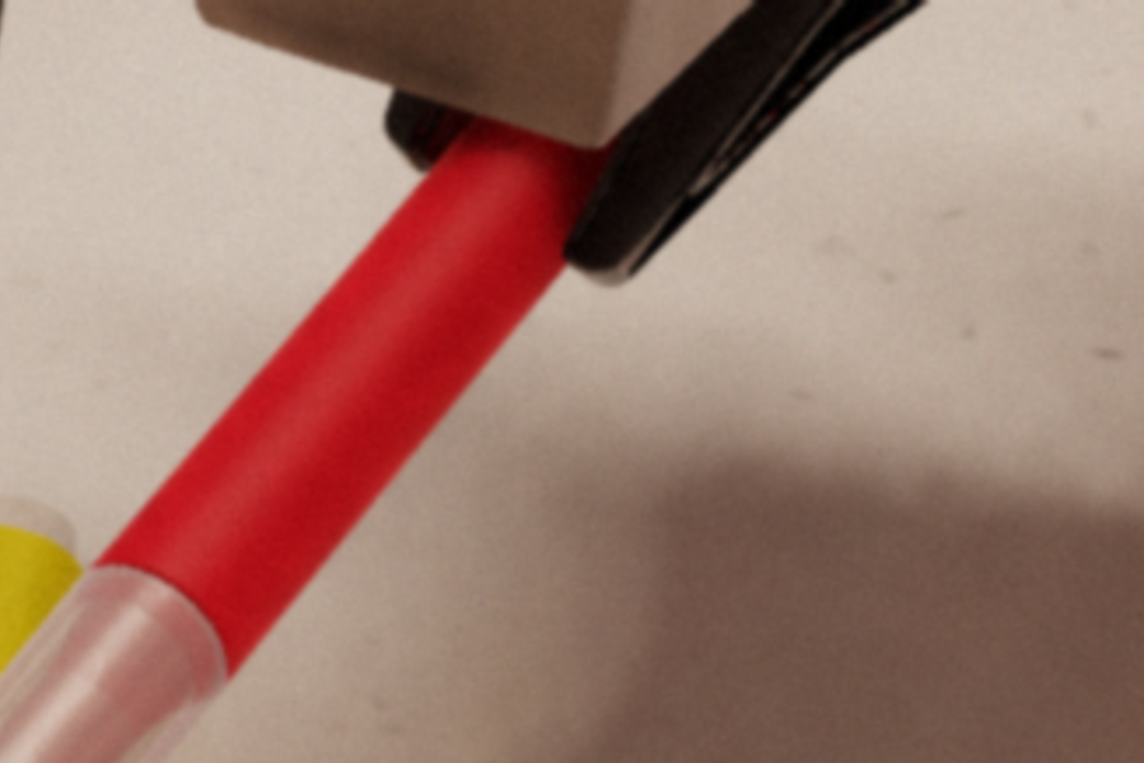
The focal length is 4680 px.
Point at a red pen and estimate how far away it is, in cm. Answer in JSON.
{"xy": [288, 439], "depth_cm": 39.3}
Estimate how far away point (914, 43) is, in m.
0.534
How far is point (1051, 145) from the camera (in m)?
0.530
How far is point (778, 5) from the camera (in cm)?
40.4
